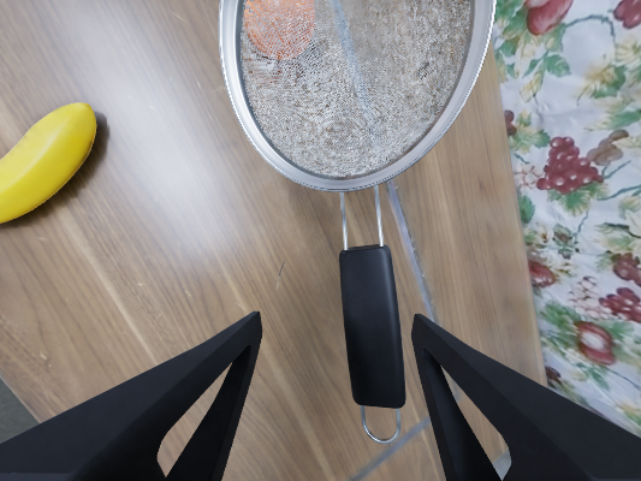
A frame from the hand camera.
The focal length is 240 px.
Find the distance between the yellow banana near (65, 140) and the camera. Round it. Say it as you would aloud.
twenty-two centimetres

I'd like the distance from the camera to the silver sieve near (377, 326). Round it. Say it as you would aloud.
thirteen centimetres

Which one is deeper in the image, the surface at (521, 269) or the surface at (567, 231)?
the surface at (521, 269)

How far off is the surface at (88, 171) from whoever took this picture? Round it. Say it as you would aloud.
twenty-six centimetres

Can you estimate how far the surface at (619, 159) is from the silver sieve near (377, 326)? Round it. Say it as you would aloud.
forty-four centimetres

